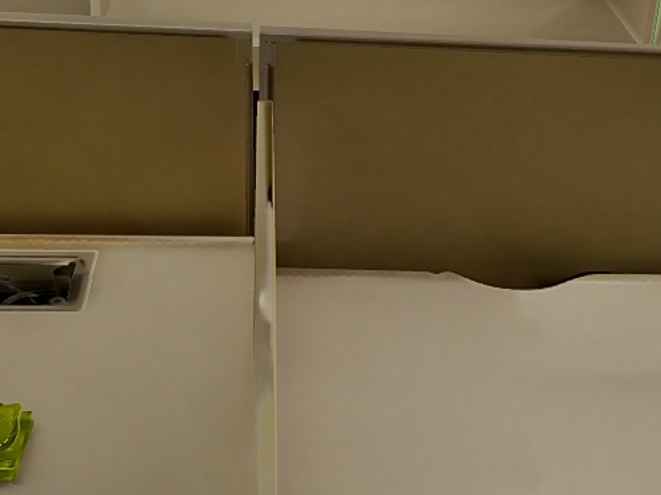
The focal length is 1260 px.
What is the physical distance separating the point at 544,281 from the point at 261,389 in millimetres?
734

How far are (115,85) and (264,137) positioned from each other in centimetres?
24.9

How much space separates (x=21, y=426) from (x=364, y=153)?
58.8cm

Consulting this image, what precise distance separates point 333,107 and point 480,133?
194mm

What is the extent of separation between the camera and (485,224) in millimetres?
1715

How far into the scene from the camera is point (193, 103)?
1616 millimetres

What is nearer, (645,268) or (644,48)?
(644,48)

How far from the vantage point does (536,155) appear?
1.667 meters

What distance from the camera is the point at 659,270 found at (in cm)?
175.8

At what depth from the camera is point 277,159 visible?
1662mm

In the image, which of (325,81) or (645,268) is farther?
(645,268)

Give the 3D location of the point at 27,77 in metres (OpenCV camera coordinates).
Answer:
(-0.362, -0.203, 1.594)

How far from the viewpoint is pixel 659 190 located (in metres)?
1.697

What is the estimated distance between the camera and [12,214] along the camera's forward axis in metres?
1.682

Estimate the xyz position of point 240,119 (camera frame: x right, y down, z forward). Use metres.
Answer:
(-0.111, -0.161, 1.628)

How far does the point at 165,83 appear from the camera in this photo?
5.257 feet
